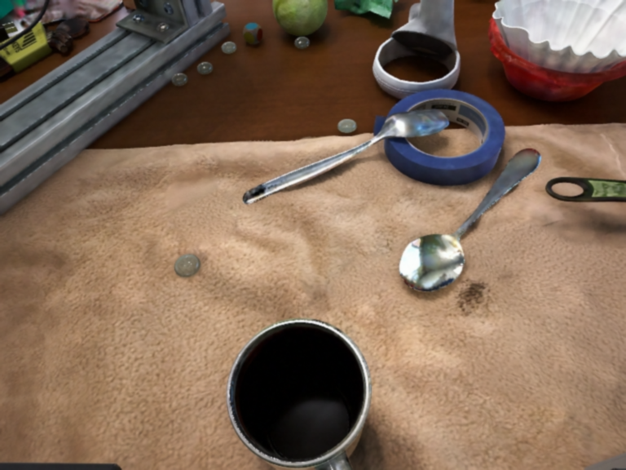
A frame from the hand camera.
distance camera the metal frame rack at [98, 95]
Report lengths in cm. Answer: That's 46.0 cm.
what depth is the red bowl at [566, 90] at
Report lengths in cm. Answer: Estimated at 44.9 cm.
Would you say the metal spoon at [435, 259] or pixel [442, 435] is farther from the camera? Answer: The farther one is the metal spoon at [435, 259].
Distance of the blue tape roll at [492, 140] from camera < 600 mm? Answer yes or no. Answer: Yes.
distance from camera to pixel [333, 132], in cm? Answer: 46.8 cm.
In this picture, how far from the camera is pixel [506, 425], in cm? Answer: Somewhere near 29.5 cm.
